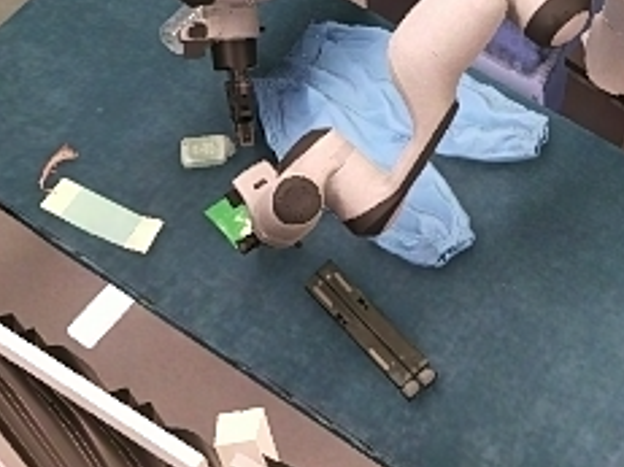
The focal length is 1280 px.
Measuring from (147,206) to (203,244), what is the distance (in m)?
0.126

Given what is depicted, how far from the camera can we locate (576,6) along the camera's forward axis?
5.581ft

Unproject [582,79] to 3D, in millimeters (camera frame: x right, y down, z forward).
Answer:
(482, -276, 2257)

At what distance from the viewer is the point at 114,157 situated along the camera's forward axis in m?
2.240

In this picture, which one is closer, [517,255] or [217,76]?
[517,255]

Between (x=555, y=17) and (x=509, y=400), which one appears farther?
(x=509, y=400)

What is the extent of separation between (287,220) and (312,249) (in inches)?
12.99

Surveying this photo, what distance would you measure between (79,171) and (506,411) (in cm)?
84.3

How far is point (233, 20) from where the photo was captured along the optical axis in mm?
2057

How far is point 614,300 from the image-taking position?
6.653 ft

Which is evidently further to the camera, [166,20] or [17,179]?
[166,20]

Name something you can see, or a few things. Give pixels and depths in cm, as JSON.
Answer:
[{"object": "folded stand", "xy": [403, 357], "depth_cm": 198.8}, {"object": "pale green bookmark", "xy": [85, 206], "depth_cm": 219.1}]

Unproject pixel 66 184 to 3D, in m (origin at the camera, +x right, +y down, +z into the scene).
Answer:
(-0.416, -0.082, 2.212)

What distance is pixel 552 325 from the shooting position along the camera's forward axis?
2015 millimetres

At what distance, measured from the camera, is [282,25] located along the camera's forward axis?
2363mm

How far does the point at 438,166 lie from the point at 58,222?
0.649 metres

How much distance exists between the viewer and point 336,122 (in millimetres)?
2201

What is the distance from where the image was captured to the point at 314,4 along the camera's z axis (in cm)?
238.4
